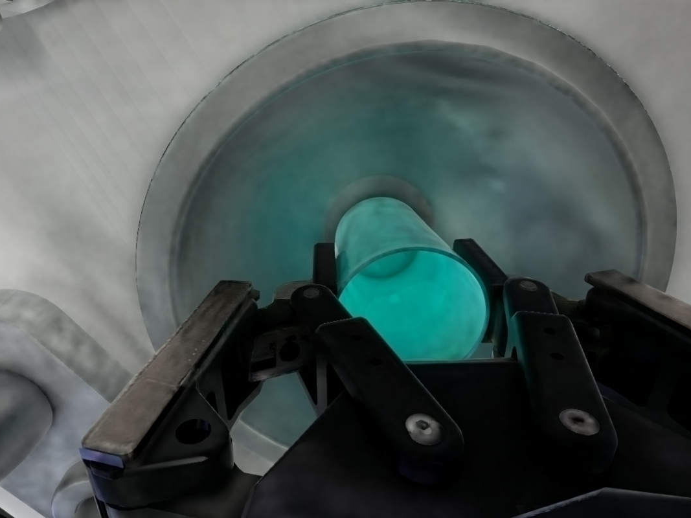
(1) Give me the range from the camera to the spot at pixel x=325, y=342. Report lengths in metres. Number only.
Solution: 0.098
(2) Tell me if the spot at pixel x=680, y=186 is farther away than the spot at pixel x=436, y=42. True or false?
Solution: True
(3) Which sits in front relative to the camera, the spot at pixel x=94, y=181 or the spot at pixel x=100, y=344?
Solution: spot at pixel x=94, y=181
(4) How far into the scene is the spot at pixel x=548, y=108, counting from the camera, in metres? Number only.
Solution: 0.137
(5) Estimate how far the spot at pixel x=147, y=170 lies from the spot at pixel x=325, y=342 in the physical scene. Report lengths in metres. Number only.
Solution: 0.071
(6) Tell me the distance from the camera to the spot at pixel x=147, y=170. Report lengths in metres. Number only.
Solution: 0.124
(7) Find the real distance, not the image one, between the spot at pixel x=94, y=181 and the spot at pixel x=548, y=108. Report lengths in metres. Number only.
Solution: 0.133
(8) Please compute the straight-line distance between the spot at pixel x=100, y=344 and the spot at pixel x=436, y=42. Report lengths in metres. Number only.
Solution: 0.136
